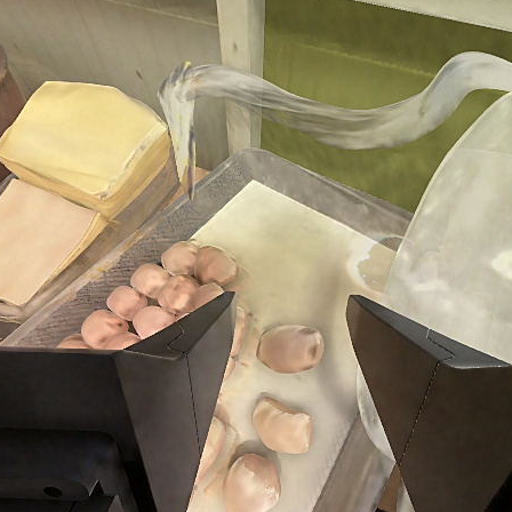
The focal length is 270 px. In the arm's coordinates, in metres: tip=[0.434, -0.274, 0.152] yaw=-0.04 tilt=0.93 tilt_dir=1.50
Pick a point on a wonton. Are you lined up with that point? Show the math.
Wonton: at (268, 414)
Going straight down, the gripper lands at: (274, 355)
Error right in the image ≈ -0.003 m
Error up in the image ≈ -0.037 m
Image right, in the arm's axes = (cos(yaw), sin(yaw)) = (cos(-0.04), sin(-0.04)) = (0.999, -0.040)
Image up, in the arm's axes = (-sin(yaw), cos(yaw)) = (0.040, 0.999)
Move = error right × image right + error up × image up = -0.003 × (0.999, -0.040) + (-0.037) × (0.040, 0.999) = (-0.004, -0.037) m
Goal = tip + move = (0.434, -0.274) + (-0.004, -0.037) = (0.430, -0.311) m
Length of the move = √((-0.004)² + (-0.037)²) = 0.037 m
Lined up (within 0.02 m)? 0.037 ≥ 0.02, so no
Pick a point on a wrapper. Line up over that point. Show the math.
Wrapper: at (23, 238)
Going straight down, the gripper lands at: (274, 355)
Error right in the image ≈ -0.207 m
Error up in the image ≈ 0.086 m
Image right, in the arm's axes = (cos(yaw), sin(yaw)) = (cos(-0.04), sin(-0.04)) = (0.999, -0.040)
Image up, in the arm's axes = (-sin(yaw), cos(yaw)) = (0.040, 0.999)
Move = error right × image right + error up × image up = -0.207 × (0.999, -0.040) + 0.086 × (0.040, 0.999) = (-0.203, 0.094) m
Goal = tip + move = (0.434, -0.274) + (-0.203, 0.094) = (0.231, -0.180) m
Length of the move = √((-0.203)² + 0.094²) = 0.224 m
Lined up already (within 0.02 m)? 0.224 ≥ 0.02, so no
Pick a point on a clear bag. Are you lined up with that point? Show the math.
Clear bag: at (182, 86)
Going straight down, the gripper lands at: (274, 355)
Error right in the image ≈ -0.084 m
Error up in the image ≈ 0.205 m
Image right, in the arm's axes = (cos(yaw), sin(yaw)) = (cos(-0.04), sin(-0.04)) = (0.999, -0.040)
Image up, in the arm's axes = (-sin(yaw), cos(yaw)) = (0.040, 0.999)
Move = error right × image right + error up × image up = -0.084 × (0.999, -0.040) + 0.205 × (0.040, 0.999) = (-0.076, 0.208) m
Goal = tip + move = (0.434, -0.274) + (-0.076, 0.208) = (0.358, -0.066) m
Length of the move = √((-0.076)² + 0.208²) = 0.221 m
Lined up (within 0.02 m)? 0.221 ≥ 0.02, so no
